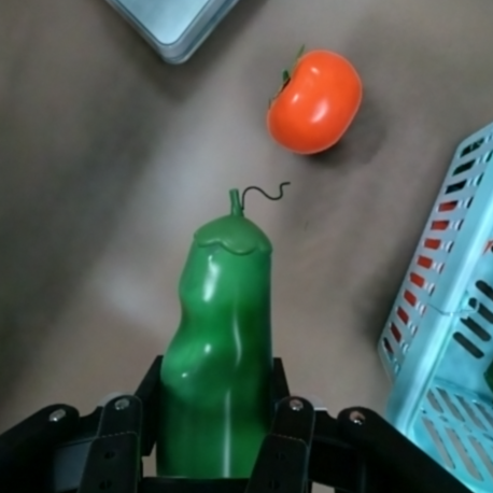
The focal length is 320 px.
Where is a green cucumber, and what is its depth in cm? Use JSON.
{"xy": [199, 379], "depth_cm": 11.7}
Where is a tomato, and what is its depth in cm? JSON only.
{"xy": [295, 122], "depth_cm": 24.9}
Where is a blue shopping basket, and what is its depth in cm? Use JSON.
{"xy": [410, 371], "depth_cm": 18.0}
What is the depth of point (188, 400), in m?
0.117
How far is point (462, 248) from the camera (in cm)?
17.2
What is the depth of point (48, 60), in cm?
38.6
